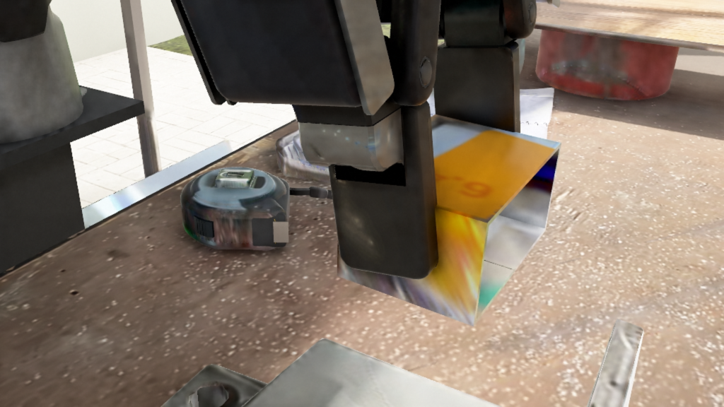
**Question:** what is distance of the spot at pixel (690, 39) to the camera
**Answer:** 66.5 cm

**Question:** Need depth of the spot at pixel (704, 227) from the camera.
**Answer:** 50.7 cm

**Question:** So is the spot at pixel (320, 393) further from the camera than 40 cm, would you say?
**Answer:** no

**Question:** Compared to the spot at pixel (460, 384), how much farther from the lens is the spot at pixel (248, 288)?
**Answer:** 6.9 cm

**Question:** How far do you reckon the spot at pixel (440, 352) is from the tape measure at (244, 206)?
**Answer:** 16.0 cm

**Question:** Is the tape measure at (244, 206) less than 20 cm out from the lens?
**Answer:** no

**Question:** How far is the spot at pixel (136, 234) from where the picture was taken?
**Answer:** 47.4 cm

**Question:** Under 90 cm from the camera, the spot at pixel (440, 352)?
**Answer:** yes

